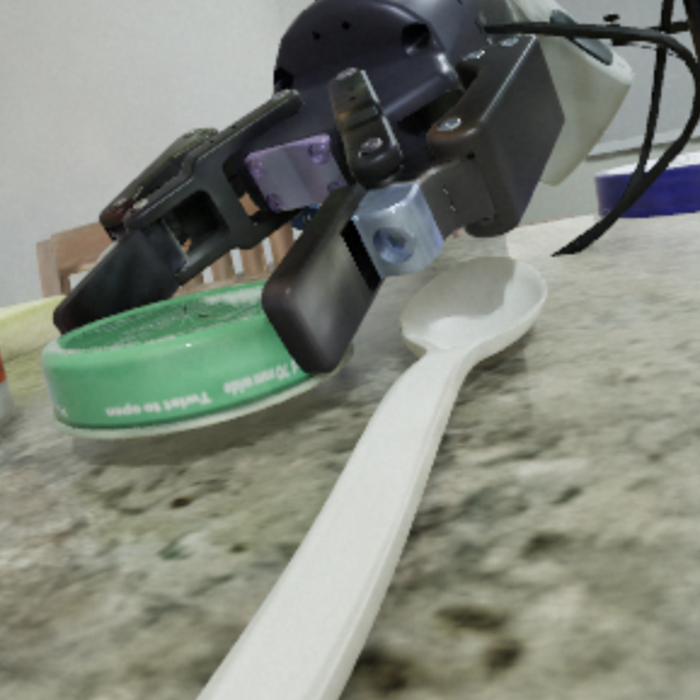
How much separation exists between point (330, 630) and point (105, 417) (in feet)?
0.25

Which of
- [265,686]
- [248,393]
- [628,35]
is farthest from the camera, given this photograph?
[628,35]

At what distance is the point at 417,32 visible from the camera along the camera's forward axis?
0.665 feet

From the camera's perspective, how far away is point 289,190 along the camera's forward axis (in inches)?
7.44

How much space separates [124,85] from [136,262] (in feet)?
3.94

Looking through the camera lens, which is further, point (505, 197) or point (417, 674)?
point (505, 197)

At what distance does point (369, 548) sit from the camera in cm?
7.2

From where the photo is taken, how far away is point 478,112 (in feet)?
0.43

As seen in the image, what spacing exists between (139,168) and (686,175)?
45.21 inches

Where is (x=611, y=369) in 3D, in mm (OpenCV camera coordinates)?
(51, 5, 124)

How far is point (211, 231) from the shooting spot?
20.6 cm

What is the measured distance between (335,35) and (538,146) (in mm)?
88

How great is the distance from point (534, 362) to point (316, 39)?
0.13 metres

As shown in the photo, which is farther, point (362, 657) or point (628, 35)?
point (628, 35)

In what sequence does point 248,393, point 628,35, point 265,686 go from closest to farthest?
point 265,686 → point 248,393 → point 628,35

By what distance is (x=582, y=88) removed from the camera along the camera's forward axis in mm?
237

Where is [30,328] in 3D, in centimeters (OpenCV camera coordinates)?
(-16.2, -0.8, 31.2)

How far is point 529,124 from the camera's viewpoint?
148mm

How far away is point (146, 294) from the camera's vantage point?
0.599 ft

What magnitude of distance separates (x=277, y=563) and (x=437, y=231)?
0.266 ft

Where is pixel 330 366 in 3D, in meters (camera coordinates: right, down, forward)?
(-0.004, 0.003, 0.127)

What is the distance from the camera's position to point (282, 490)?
10.6 centimetres
